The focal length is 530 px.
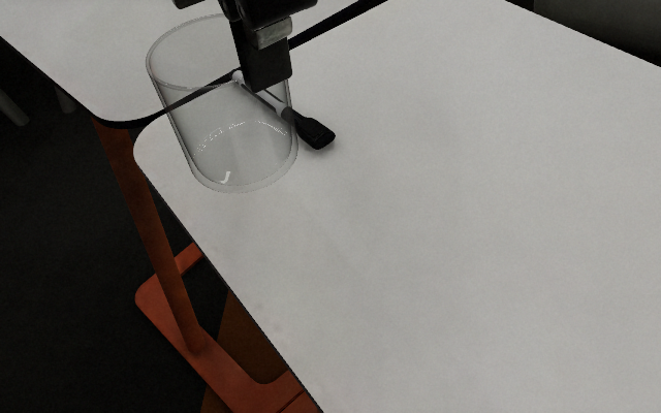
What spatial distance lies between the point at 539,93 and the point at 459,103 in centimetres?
6.1

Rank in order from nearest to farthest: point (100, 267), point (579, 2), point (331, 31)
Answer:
point (331, 31)
point (579, 2)
point (100, 267)

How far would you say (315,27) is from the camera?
1.637 ft

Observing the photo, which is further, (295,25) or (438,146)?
(295,25)

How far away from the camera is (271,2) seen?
0.606 ft

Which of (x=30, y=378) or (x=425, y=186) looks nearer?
(x=425, y=186)

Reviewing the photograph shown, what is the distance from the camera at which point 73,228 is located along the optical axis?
1.221m

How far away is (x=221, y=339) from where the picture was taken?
994 millimetres

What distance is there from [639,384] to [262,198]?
0.234m

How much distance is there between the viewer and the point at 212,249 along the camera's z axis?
328mm

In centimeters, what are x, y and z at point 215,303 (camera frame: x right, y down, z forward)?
(-22.7, 19.1, 105.0)

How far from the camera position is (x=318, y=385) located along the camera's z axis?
26.4 centimetres

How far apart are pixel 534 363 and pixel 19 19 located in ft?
1.938

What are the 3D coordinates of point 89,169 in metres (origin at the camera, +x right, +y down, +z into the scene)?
(-0.614, -0.093, 1.354)

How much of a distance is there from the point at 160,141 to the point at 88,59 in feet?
0.518

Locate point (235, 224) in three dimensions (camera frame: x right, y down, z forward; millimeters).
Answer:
(-60, 12, 340)

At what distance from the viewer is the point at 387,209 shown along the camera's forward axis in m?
0.337

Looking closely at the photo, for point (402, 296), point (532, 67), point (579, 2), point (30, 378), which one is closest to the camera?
point (402, 296)

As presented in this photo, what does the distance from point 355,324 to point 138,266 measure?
0.945 meters

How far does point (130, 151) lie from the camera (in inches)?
25.64

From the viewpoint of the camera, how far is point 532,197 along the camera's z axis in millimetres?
331

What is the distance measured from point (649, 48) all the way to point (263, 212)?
0.775 metres

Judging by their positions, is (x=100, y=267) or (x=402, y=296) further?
(x=100, y=267)
